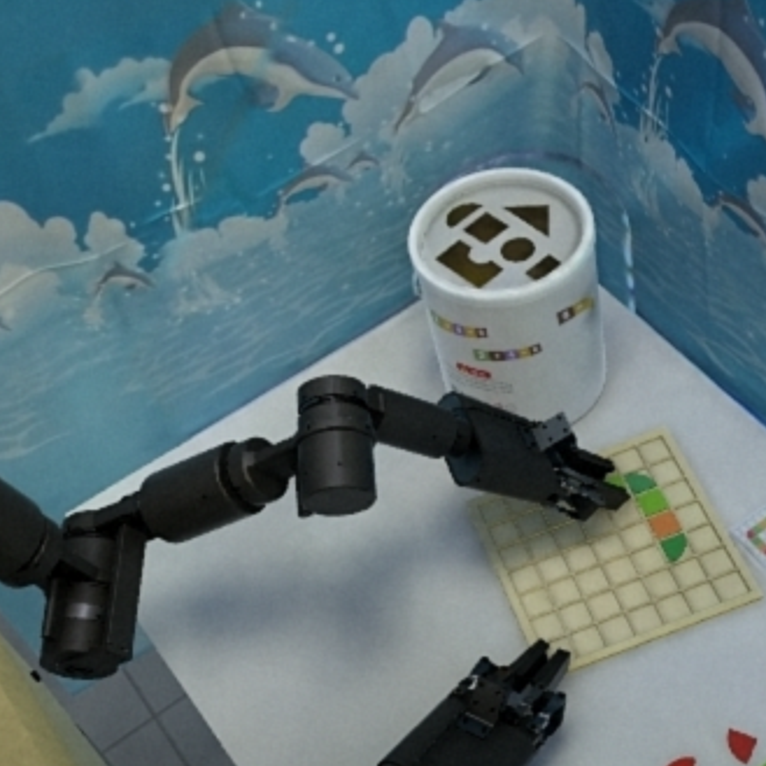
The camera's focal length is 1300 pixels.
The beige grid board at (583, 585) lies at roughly 4.1 ft from the camera.
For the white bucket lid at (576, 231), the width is 0.6 ft.
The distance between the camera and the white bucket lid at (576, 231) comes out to 4.1 ft.
